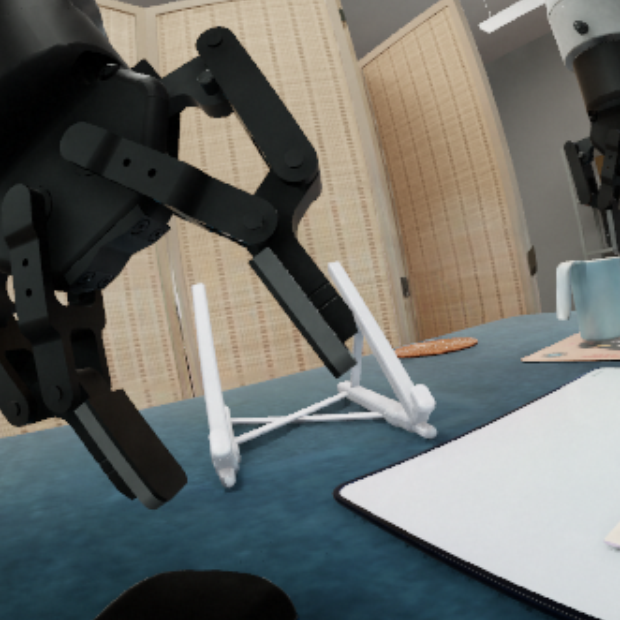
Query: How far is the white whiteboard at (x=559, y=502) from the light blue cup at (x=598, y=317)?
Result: 41.1 cm
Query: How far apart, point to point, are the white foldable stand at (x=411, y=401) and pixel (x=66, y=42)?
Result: 29.3 cm
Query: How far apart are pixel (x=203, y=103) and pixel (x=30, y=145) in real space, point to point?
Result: 5.9 cm
